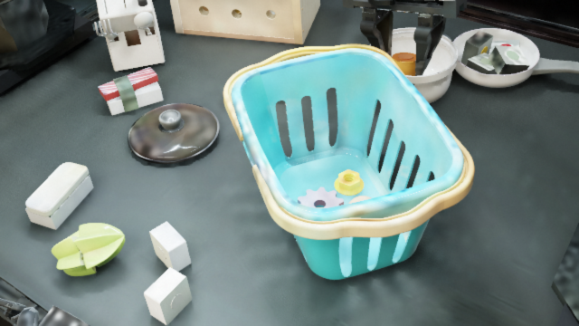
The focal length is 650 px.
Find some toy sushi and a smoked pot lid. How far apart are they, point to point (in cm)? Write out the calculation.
Toy sushi: pixel (153, 94), depth: about 88.8 cm
Smoked pot lid: pixel (184, 125), depth: about 83.0 cm
Offset in the image plane: about 6.8 cm
Depth offset = 88.8 - 83.0 = 5.8 cm
Straight-line distance = sqrt(offset in the image plane^2 + depth offset^2) = sqrt(6.8^2 + 5.8^2) = 8.9 cm
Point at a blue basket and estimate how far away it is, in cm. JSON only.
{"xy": [380, 231], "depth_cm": 54.4}
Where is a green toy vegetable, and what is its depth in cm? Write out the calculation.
Pixel: (73, 256)
Opposite edges: (56, 266), (83, 253)
Size in the image = sqrt((83 - 56)^2 + (266 - 253)^2) = 30 px
True size: about 3.0 cm
Depth = focal length * true size / size in the image = 650 * 3.0 / 30 = 65.0 cm
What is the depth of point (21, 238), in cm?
72.7
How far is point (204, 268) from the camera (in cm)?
68.3
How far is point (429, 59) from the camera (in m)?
0.825
